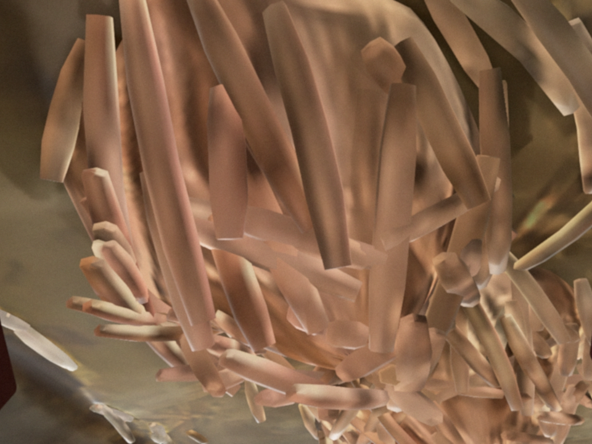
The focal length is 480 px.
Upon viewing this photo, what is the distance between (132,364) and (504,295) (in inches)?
3.79

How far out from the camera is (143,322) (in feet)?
0.22

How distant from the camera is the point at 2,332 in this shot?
2.95 inches

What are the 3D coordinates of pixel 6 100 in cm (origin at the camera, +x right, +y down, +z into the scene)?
(-4.1, -1.7, 6.9)

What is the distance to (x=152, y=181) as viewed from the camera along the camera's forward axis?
0.154ft

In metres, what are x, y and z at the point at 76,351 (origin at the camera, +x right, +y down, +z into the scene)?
(-0.057, 0.033, 0.125)

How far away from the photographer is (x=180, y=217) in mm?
46

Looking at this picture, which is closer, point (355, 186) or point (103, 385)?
point (355, 186)

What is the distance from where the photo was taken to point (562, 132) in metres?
0.08

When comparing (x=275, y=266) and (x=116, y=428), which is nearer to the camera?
(x=275, y=266)

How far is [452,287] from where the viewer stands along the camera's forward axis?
5.6cm

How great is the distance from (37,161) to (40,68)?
18mm

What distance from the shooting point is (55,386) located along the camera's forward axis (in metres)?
0.14

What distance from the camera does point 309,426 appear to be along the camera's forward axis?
13.1 cm

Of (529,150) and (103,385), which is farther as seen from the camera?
(103,385)

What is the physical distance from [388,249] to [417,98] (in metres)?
0.02
